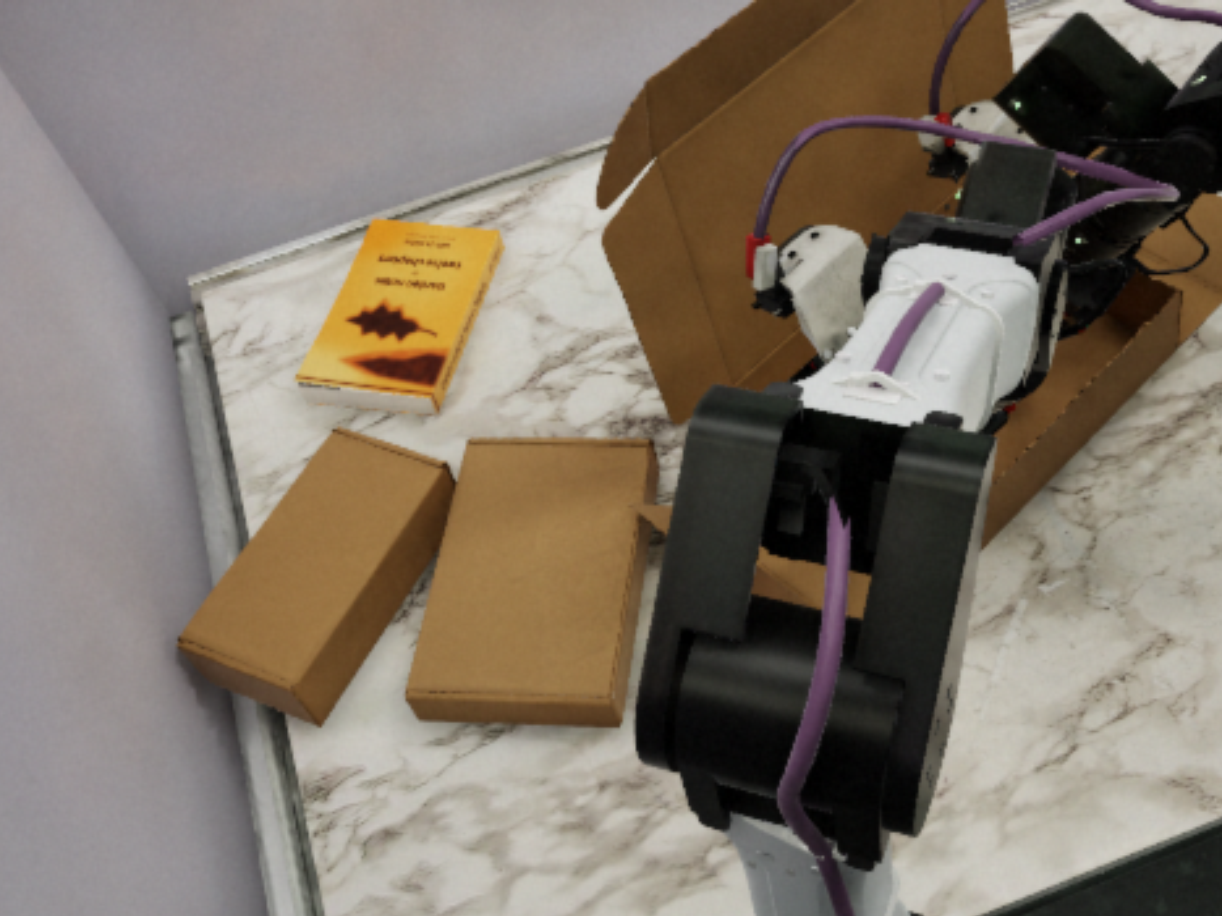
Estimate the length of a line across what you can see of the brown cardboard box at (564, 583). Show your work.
True size ~ 13.6 cm
Edge pixels: (437, 565), (640, 595)
Size in the image = sqrt((640 - 437)**2 + (595 - 565)**2) = 205 px
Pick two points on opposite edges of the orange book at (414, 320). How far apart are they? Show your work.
True size ~ 11.2 cm
Edge pixels: (340, 291), (468, 342)
Size in the image = sqrt((468 - 340)**2 + (342 - 291)**2) = 138 px
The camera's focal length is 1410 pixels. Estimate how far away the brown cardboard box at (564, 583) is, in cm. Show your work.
Distance from the camera = focal length * true size / size in the image = 1410 * 13.6 / 205 = 93.5 cm
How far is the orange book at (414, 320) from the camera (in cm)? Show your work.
Distance from the camera = focal length * true size / size in the image = 1410 * 11.2 / 138 = 114.4 cm
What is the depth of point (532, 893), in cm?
82.7
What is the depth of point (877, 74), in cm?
92.2
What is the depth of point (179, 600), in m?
0.951
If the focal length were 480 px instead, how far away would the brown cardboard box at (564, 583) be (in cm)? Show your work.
Distance from the camera = focal length * true size / size in the image = 480 * 13.6 / 205 = 31.8 cm
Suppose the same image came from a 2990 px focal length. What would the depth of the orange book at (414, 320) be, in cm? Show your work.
Distance from the camera = focal length * true size / size in the image = 2990 * 11.2 / 138 = 242.7 cm
